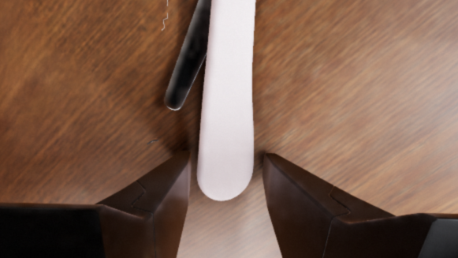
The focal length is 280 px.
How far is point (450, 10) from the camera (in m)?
0.090
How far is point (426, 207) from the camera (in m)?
0.121
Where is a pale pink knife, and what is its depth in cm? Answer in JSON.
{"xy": [217, 181], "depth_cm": 10.6}
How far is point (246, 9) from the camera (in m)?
0.082
